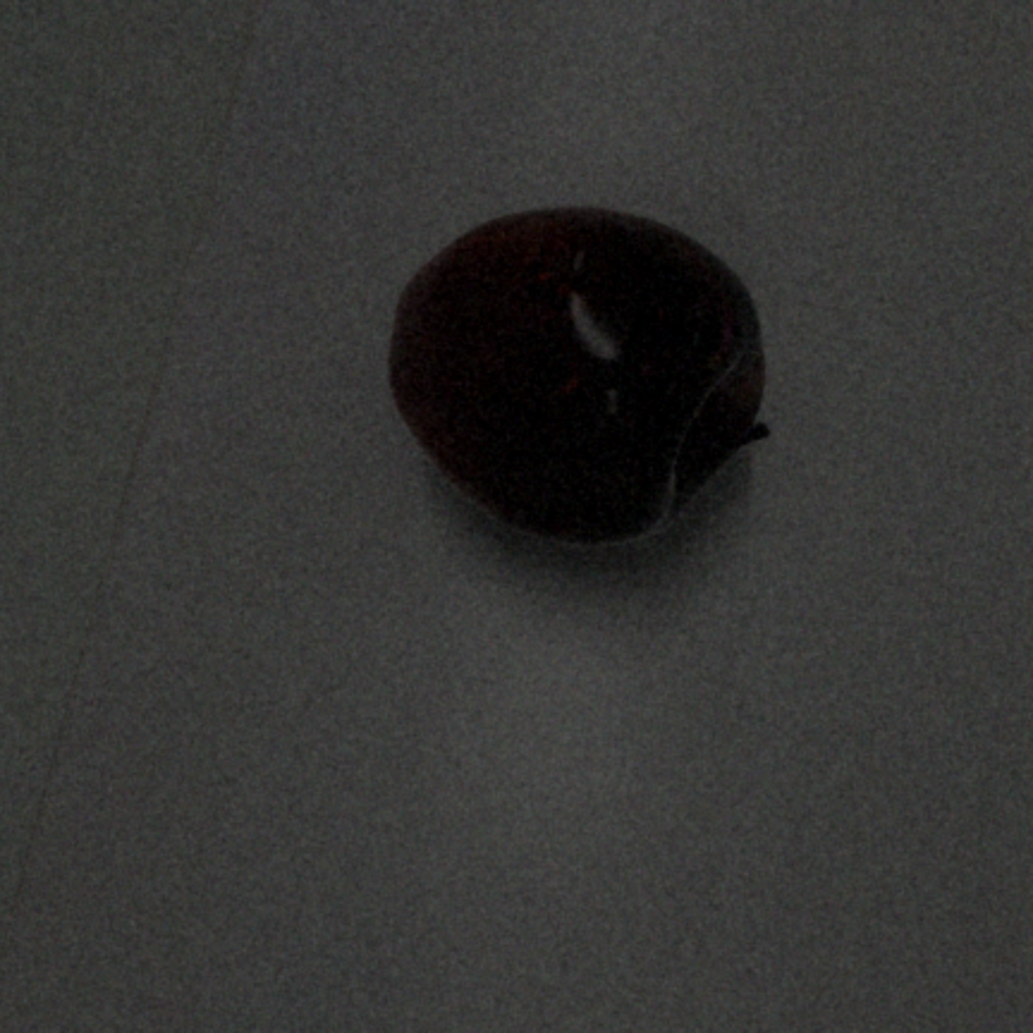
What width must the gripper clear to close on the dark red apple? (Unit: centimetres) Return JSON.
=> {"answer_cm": 7.6}
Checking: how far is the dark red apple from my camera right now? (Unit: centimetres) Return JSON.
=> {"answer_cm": 14.0}
